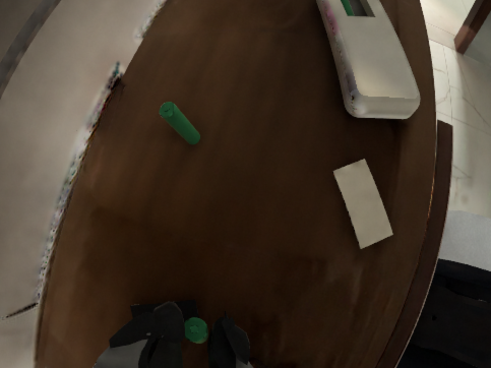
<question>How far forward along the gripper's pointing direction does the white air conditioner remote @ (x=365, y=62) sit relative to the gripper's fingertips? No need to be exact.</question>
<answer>8 centimeters</answer>
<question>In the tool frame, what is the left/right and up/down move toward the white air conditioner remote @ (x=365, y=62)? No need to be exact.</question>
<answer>11 centimeters to the right, 13 centimeters up</answer>
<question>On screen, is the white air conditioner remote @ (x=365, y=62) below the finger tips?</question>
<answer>no</answer>
